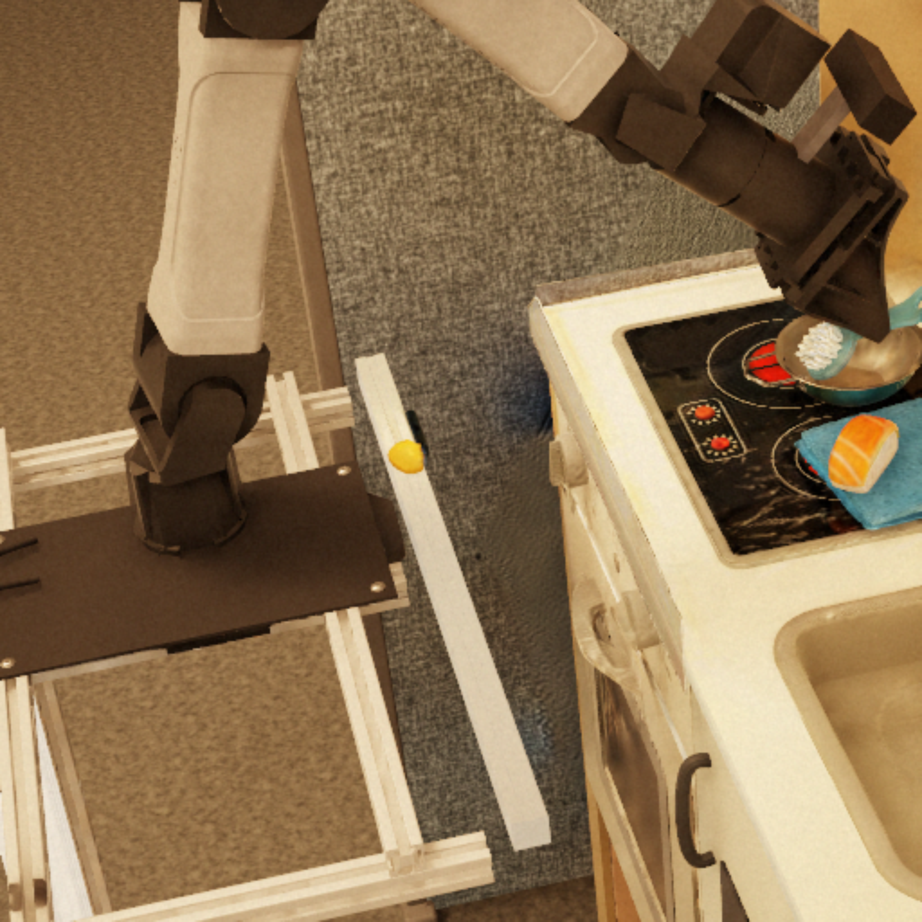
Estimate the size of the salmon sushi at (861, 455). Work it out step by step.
True size ≈ 5.2 cm
Endpoints: (844, 489), (880, 418)
Apparent size = √((880 - 844)² + (489 - 418)²) = 80 px
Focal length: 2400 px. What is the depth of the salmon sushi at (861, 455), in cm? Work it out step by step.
Depth = focal length × true size / apparent size = 2400 × 5.2 / 80 = 156.0 cm
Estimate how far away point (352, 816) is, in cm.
227.9
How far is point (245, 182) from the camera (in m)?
1.34
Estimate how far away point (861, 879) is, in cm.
123.4
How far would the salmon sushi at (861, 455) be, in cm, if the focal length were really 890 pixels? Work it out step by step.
Depth = focal length × true size / apparent size = 890 × 5.2 / 80 = 57.9 cm
